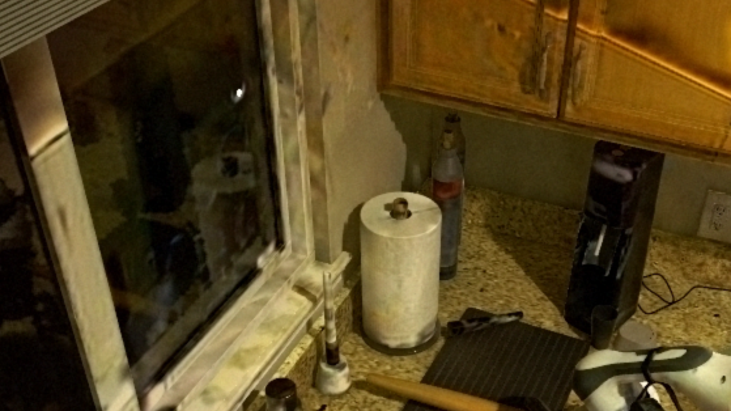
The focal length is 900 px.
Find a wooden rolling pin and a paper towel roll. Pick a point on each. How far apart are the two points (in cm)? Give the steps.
Wooden rolling pin: at (426, 395), depth ≈ 173.2 cm
Paper towel roll: at (413, 306), depth ≈ 181.9 cm
Gap across the image ≈ 17.0 cm
Depth gap = 181.9 - 173.2 = 8.7 cm
Straight-line distance = √(gap across the image² + depth gap²) = √(17.0² + 8.7²) = 19.1 cm
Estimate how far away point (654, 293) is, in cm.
206.3
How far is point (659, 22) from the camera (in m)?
1.494
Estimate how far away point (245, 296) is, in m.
1.638
